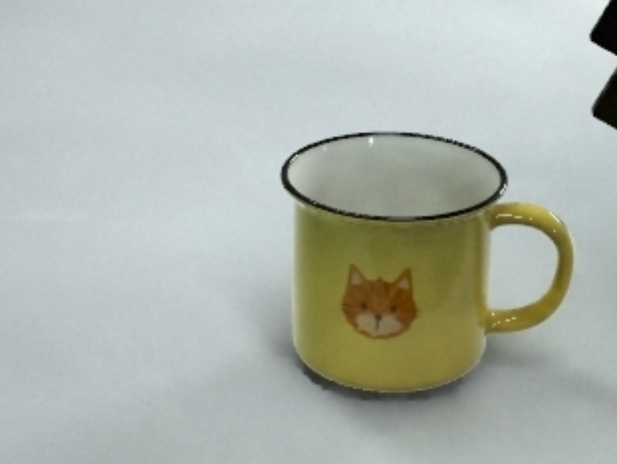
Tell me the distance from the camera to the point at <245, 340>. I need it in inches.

about 27.6 in

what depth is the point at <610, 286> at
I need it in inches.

about 29.5 in

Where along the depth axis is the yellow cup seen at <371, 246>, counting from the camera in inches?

about 24.5 in

